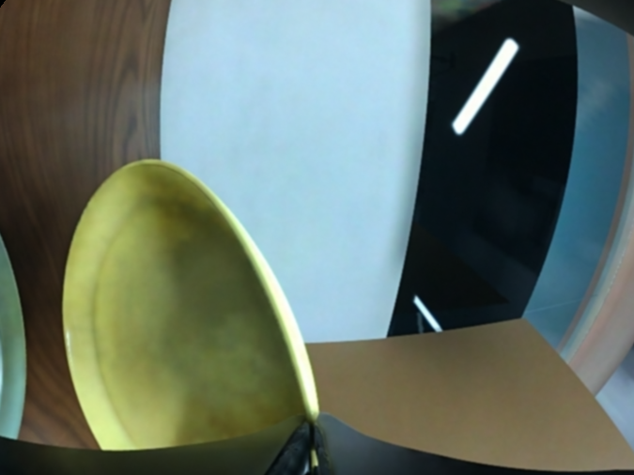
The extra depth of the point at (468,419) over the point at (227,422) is 222 millimetres.
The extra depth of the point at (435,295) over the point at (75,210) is 337 millimetres.
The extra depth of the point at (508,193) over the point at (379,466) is 416 millimetres.
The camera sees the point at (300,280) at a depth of 427 millimetres.
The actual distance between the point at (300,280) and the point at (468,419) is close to 350 millimetres.
